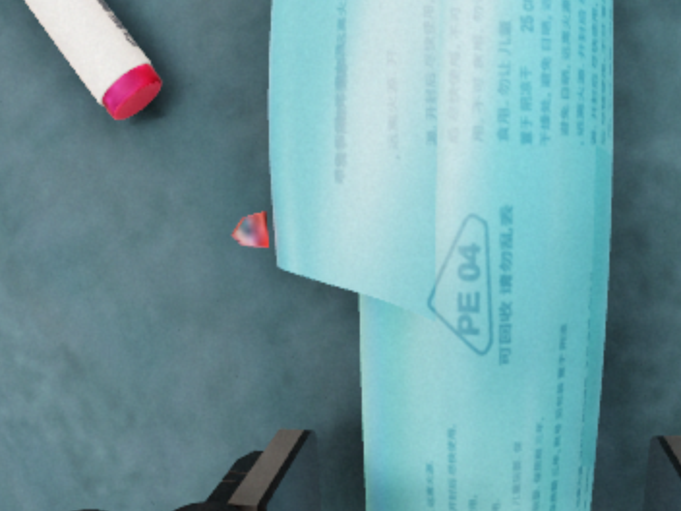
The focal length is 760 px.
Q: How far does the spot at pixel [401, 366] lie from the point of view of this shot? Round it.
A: Around 12 centimeters
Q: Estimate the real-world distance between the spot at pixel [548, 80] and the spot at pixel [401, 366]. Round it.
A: Around 5 centimeters
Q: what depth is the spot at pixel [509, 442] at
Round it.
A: Around 12 centimeters
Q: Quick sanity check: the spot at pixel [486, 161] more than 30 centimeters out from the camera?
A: Nope
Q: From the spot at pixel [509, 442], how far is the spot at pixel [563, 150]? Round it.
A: Around 5 centimeters
